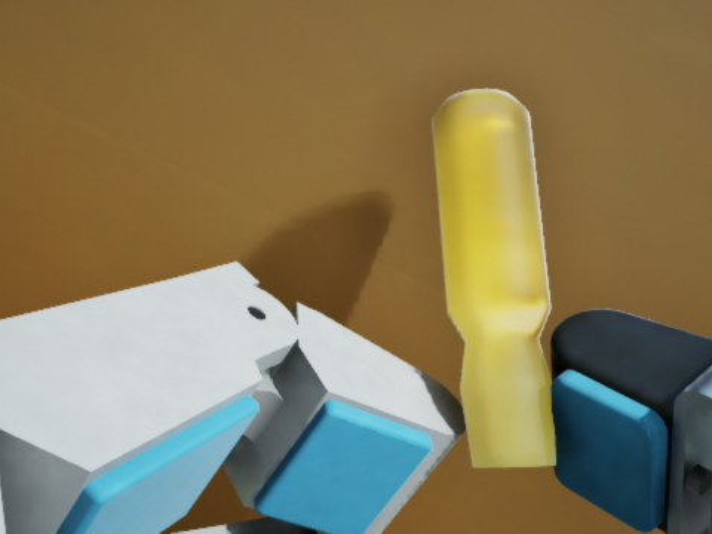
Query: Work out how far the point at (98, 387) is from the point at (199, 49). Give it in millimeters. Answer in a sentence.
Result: A string stretched from the point at (98, 387) to the point at (199, 49) would measure 92 mm.
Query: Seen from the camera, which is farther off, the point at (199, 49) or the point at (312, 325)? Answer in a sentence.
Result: Measured from the camera, the farther of the point at (199, 49) and the point at (312, 325) is the point at (199, 49).
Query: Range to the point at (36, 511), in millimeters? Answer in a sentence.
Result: Relative to the camera, the point at (36, 511) sits at a depth of 98 mm.
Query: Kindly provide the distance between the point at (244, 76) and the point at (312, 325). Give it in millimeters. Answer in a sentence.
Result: A straight line from the point at (244, 76) to the point at (312, 325) would be 59 mm long.
